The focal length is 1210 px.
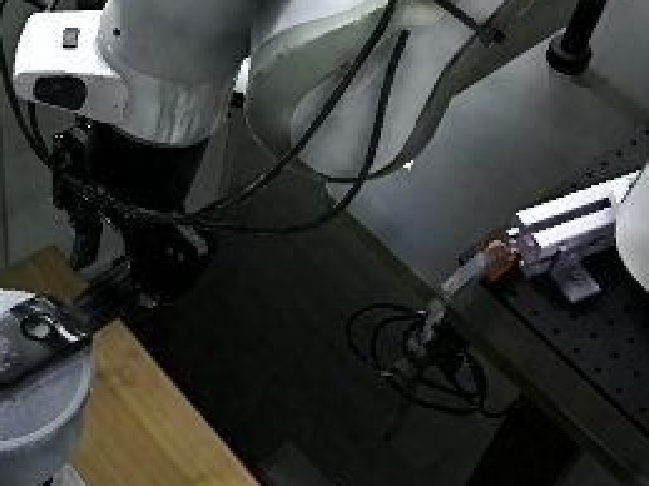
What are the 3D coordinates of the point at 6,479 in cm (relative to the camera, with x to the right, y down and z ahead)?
(-22.0, 16.3, 83.8)

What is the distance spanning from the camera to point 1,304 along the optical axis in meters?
0.855

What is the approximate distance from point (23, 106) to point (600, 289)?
32.83 inches

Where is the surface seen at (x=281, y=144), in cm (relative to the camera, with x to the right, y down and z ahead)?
(-2.2, -5.1, 62.3)

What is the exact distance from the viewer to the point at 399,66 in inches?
23.50

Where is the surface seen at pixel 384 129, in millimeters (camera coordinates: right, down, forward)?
(31, -58, 613)

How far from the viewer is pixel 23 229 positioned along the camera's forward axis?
178.4 cm

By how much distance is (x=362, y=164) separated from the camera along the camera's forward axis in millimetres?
626

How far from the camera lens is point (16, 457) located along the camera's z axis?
0.816 m

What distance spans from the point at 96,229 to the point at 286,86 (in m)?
0.297

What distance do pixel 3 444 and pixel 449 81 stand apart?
393 millimetres

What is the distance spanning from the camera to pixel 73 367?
83.5 centimetres

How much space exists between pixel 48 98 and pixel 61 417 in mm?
227

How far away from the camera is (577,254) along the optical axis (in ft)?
3.630

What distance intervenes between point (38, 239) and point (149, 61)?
1200 millimetres

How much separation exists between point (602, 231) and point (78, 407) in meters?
0.532

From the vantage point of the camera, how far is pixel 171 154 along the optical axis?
73.9 cm

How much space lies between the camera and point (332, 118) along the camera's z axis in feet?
1.988
